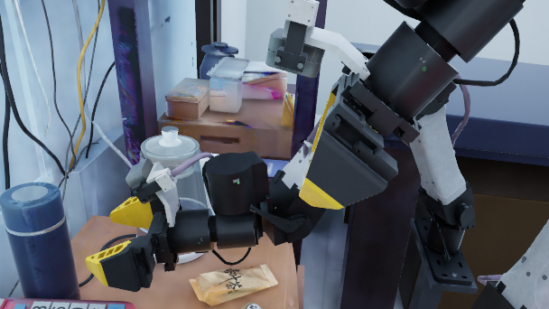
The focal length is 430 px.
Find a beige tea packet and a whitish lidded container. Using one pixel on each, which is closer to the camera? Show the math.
Beige tea packet: pixel (254, 278), depth ≈ 68.7 cm
Whitish lidded container: pixel (230, 90), depth ≈ 85.4 cm
Compare the depths: 68.7 < 85.4
Answer: beige tea packet
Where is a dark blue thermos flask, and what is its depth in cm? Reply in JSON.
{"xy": [57, 274], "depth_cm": 56.2}
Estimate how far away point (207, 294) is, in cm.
63.7
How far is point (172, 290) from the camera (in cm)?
66.6
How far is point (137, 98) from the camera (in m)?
0.726
